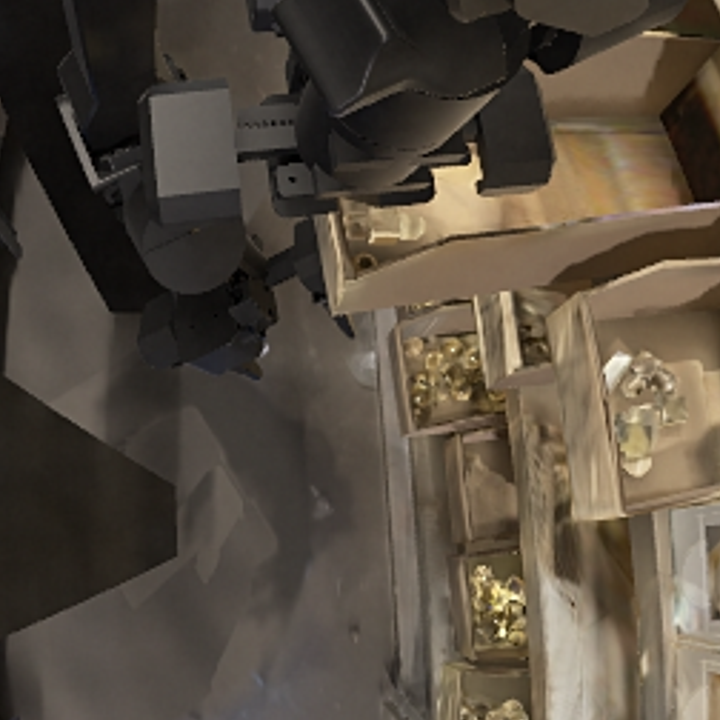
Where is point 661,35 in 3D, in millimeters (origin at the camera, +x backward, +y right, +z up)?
(-371, 202, 205)

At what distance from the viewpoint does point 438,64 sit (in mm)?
157

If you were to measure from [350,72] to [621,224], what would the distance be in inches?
9.19

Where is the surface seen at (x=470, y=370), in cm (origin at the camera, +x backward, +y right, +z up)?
(-81.1, 13.4, -1.3)

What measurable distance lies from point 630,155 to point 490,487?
1.485 ft

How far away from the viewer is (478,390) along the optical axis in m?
0.822

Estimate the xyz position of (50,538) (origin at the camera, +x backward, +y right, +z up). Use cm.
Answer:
(-39.5, -19.9, -12.2)

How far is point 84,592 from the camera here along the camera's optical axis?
476 millimetres

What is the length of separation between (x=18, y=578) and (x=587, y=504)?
0.324 m

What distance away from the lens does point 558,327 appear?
0.398 meters

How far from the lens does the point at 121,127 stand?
35.3 cm

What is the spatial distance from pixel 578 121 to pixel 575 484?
0.266 metres

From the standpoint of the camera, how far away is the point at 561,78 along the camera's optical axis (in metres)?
0.406

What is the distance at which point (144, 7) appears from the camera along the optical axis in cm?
25.1

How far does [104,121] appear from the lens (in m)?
0.338

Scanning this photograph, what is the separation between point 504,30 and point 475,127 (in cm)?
11.9

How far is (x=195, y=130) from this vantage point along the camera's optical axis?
9.93 inches

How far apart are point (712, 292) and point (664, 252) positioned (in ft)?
0.140
